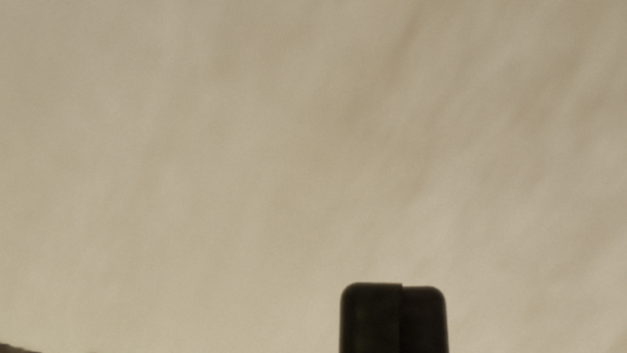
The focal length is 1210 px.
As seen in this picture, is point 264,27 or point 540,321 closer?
point 264,27

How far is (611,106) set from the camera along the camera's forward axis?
240 millimetres

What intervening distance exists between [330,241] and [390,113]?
3.9cm

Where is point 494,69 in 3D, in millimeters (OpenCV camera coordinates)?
(36, -21, 236)

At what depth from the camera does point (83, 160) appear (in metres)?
0.259

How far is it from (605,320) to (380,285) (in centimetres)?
16.3

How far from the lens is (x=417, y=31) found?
231mm

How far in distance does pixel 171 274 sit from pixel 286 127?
53 millimetres

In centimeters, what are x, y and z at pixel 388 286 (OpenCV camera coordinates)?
(0.8, 1.2, 13.2)

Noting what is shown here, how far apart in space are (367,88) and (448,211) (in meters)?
0.038

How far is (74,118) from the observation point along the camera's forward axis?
252 millimetres

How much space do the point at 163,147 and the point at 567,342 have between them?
10.9 centimetres

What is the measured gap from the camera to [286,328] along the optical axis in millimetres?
291

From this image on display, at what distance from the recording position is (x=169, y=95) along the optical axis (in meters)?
0.246

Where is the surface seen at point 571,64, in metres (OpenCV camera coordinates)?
(0.050, -0.022, 0.234)

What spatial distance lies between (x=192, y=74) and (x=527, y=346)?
0.357 ft

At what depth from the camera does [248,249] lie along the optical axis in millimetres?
274

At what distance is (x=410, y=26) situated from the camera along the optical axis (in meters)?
0.231

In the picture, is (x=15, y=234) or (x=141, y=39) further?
(x=15, y=234)

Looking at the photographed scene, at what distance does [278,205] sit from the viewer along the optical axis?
0.867ft
